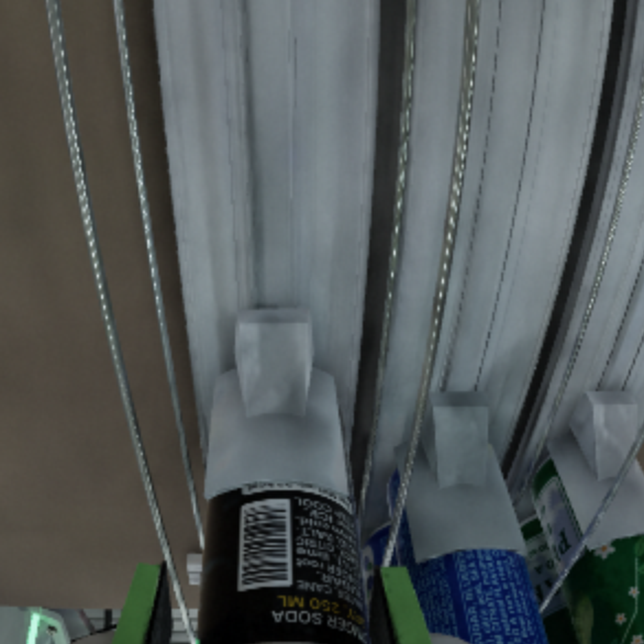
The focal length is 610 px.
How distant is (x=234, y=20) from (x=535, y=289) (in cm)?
14.1

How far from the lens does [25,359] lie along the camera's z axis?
234 mm

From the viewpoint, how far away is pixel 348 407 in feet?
0.81

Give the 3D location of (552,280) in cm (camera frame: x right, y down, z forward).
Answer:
(8.7, -1.7, 22.0)

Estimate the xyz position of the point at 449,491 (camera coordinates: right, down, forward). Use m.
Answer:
(0.052, 0.066, 0.232)

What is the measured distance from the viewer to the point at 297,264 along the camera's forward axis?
209 mm

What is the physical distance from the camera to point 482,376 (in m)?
0.24

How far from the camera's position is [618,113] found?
185 millimetres

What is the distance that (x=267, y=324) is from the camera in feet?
0.69

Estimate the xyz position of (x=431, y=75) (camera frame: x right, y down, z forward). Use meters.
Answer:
(0.035, -0.076, 0.176)

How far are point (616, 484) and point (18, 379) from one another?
23.8cm

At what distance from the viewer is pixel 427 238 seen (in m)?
0.21

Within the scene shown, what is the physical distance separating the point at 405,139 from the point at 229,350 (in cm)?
10.6

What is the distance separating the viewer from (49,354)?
23.4cm

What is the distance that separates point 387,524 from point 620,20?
0.798 feet

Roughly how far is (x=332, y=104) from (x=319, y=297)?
0.07m

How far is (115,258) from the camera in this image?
21.3 cm

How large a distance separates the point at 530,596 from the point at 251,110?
192 millimetres
